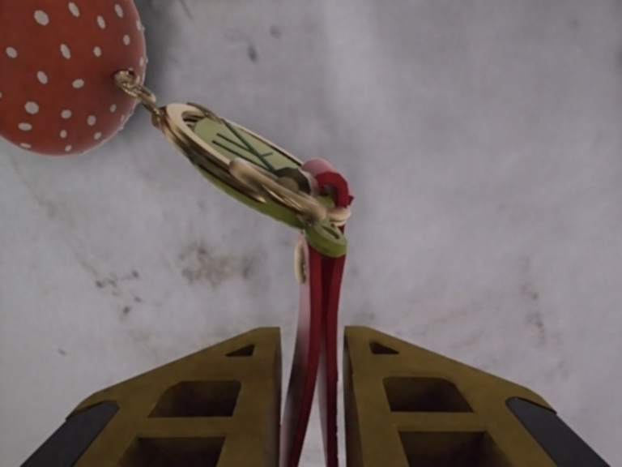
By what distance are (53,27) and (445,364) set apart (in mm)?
83

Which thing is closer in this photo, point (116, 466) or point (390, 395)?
point (116, 466)

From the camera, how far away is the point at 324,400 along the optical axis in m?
0.070

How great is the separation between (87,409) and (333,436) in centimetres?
3.8

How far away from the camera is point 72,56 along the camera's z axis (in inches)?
2.78

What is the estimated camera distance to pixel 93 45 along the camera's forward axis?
73 millimetres

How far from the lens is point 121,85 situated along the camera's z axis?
7.3 centimetres

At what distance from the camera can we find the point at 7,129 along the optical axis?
2.82 inches

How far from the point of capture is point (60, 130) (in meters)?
0.076

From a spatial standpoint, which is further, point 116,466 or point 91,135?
point 91,135

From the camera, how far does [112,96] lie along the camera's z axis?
0.268ft

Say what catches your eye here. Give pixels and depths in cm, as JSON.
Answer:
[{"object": "mushroom keychain", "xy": [68, 79], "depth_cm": 7.2}]

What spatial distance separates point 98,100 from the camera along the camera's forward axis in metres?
0.079

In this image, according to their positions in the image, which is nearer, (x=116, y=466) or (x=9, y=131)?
(x=116, y=466)

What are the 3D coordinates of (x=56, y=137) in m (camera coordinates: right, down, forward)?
(-0.048, -0.018, 0.077)

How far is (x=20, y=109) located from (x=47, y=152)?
0.012m

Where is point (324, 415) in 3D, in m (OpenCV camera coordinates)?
(0.002, 0.032, 0.072)

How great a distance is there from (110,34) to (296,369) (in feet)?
0.234
